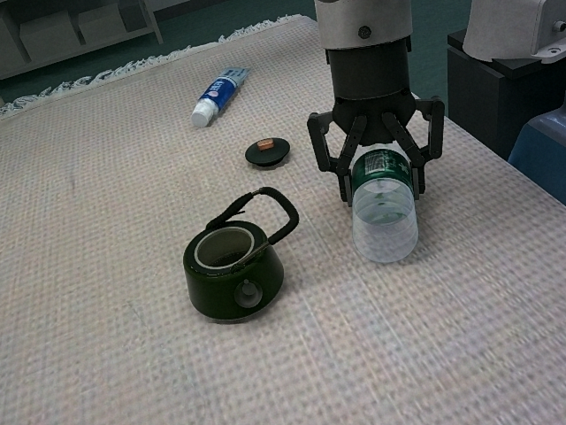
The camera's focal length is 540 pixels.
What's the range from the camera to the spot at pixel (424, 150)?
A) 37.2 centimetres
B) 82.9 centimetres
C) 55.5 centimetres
C
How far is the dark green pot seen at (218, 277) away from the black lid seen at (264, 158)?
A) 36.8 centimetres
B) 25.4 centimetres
B
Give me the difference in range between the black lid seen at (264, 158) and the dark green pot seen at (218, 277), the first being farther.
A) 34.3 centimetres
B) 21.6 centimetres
B
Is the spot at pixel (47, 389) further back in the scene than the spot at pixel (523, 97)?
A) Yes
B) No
B
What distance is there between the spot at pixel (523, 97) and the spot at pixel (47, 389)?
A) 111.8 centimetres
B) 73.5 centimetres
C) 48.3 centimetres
B
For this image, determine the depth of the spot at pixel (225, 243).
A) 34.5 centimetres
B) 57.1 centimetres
B
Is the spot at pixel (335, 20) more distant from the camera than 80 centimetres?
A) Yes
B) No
B
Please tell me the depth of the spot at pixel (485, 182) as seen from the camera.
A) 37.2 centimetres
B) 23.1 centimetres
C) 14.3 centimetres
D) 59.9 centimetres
D
